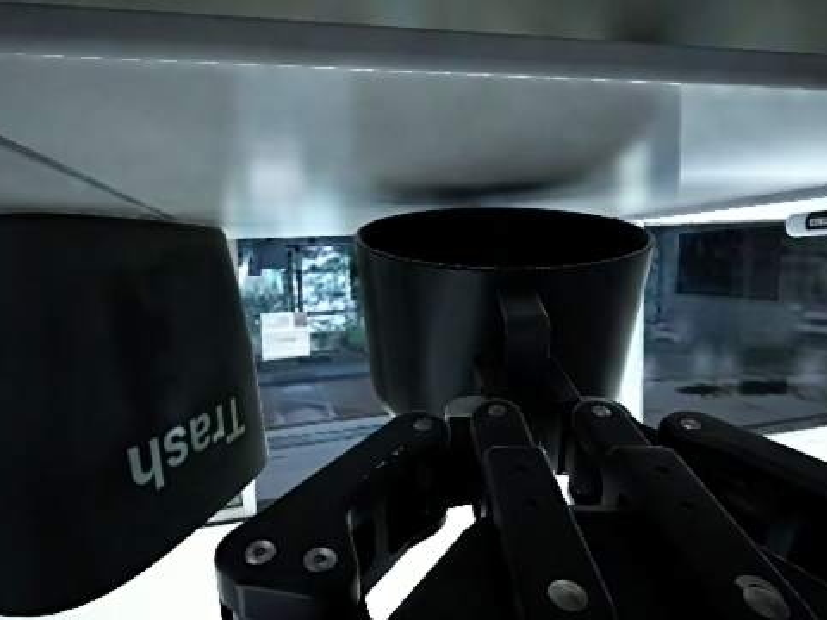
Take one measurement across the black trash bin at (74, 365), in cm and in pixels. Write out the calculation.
Physical size: about 17.4 cm
Opposite edges: (71, 609), (77, 213)
Size in the image = sqrt((77 - 71)^2 + (609 - 213)^2) = 396 px
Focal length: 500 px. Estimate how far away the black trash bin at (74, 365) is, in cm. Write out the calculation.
Depth = focal length * physical size / size in the image = 500 * 17.4 / 396 = 22.0 cm
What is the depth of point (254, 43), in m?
0.068
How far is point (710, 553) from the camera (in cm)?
7.1
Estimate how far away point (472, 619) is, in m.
0.069
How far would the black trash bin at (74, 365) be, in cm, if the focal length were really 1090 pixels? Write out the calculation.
Depth = focal length * physical size / size in the image = 1090 * 17.4 / 396 = 47.9 cm
